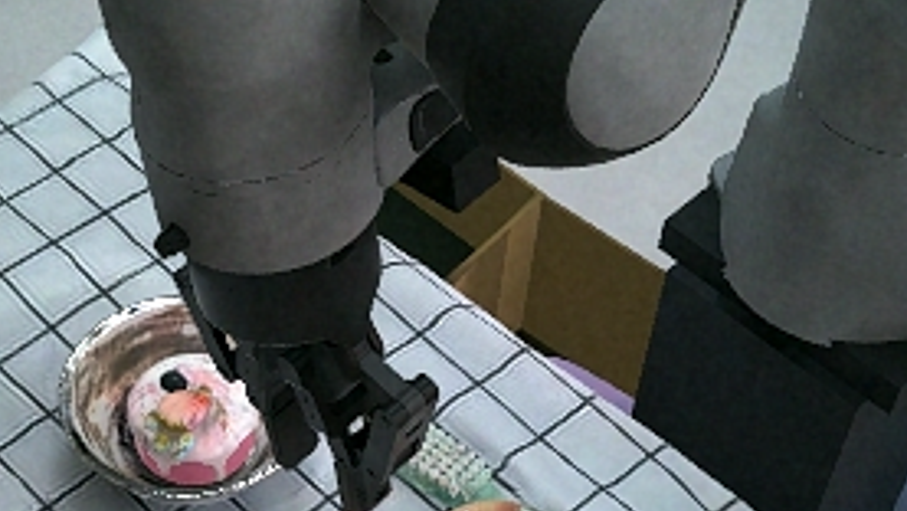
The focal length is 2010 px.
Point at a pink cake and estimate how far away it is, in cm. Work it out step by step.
Pixel: (211, 440)
Endpoints: (127, 419), (257, 419)
Apparent size = 257 - 127 = 130 px
Actual size: about 6.8 cm
Distance from the camera = focal length * actual size / apparent size = 2010 * 6.8 / 130 = 105.1 cm
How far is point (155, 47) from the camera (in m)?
0.66
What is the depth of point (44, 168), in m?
1.22
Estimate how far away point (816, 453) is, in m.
1.19
